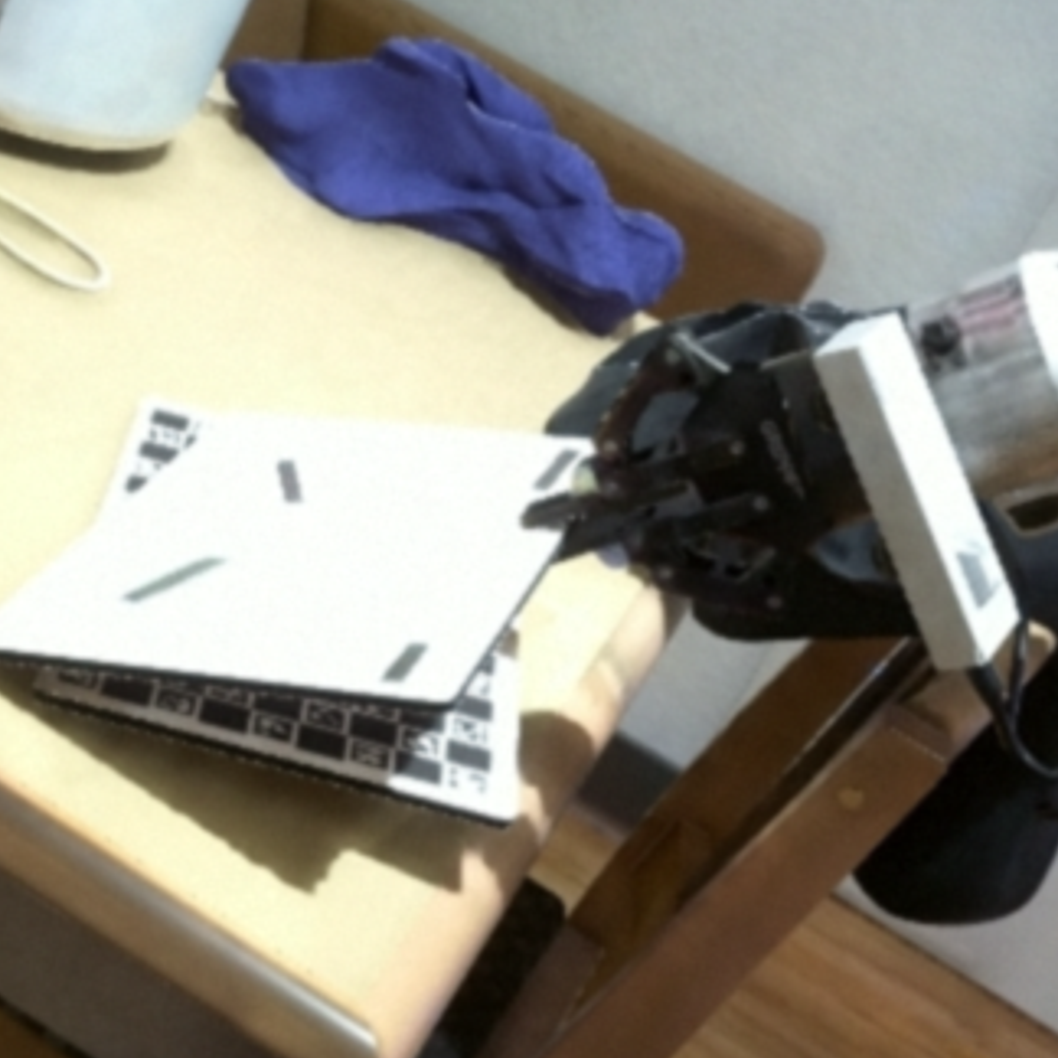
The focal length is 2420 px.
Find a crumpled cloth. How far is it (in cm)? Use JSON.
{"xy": [462, 184], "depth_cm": 161.7}
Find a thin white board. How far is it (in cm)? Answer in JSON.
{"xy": [266, 543], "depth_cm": 103.8}
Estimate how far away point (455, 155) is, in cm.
160.7
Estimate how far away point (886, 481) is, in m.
0.89
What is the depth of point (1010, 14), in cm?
225.9
